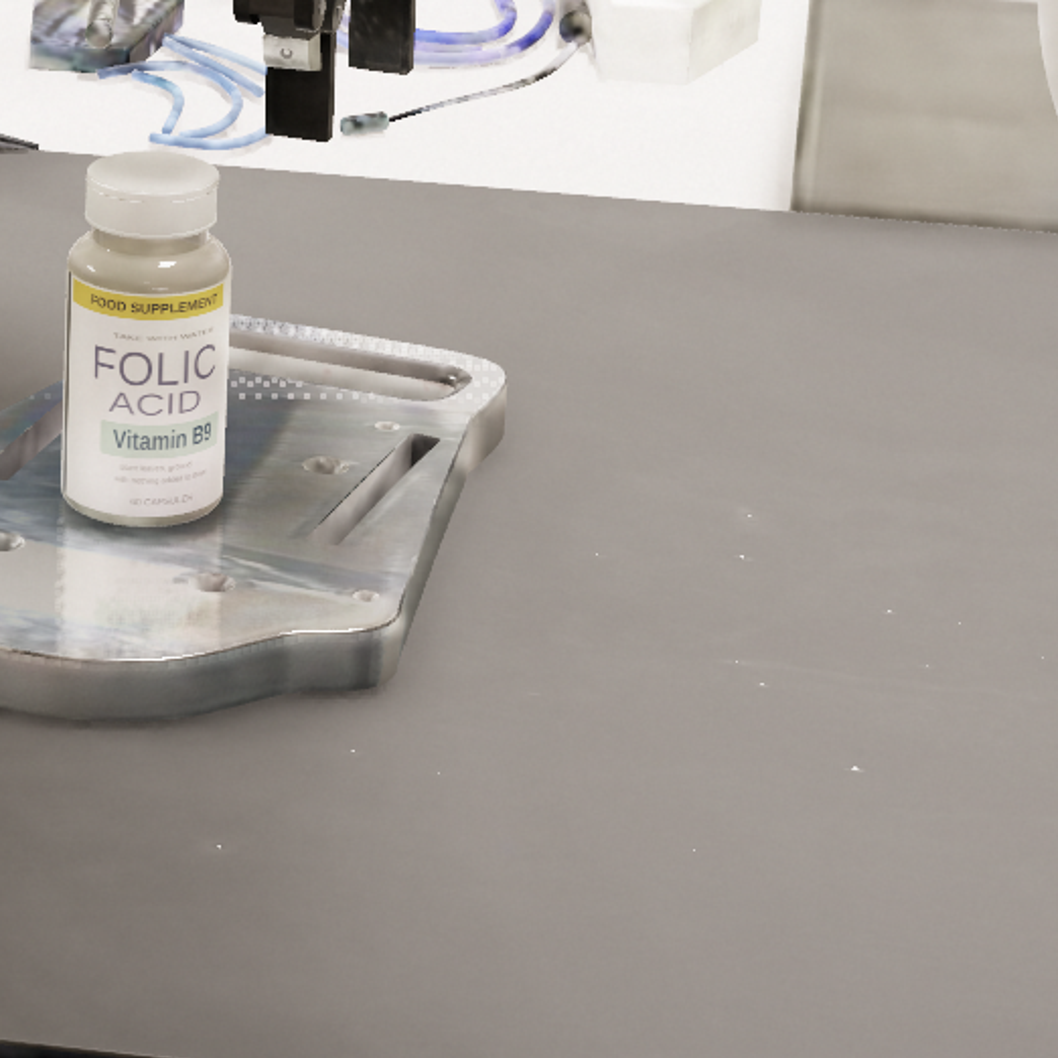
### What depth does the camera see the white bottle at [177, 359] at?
1.47 metres.

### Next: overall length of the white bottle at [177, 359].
0.09 metres.

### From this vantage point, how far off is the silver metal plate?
1.49 metres.

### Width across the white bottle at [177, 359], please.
0.05 metres.

